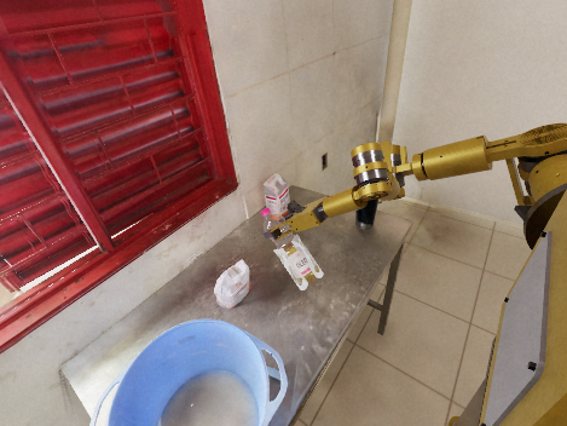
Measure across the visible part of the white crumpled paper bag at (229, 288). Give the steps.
Real span ≈ 14.6 cm
Edge pixels: (216, 302), (248, 270)
Span in the image = sqrt((248 - 216)^2 + (302 - 270)^2) = 45 px
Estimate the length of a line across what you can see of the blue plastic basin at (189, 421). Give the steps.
Real span ≈ 36.5 cm
Edge pixels: (102, 392), (285, 392)
Span in the image = 285 - 102 = 183 px
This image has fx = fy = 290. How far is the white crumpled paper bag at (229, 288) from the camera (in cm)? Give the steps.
Depth = focal length * real span / span in the image = 290 * 14.6 / 45 = 94.1 cm
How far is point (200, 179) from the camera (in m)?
1.181
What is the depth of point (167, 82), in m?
0.964
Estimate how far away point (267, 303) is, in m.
0.921
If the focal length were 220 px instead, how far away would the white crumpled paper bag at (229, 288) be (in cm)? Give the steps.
Depth = focal length * real span / span in the image = 220 * 14.6 / 45 = 71.4 cm
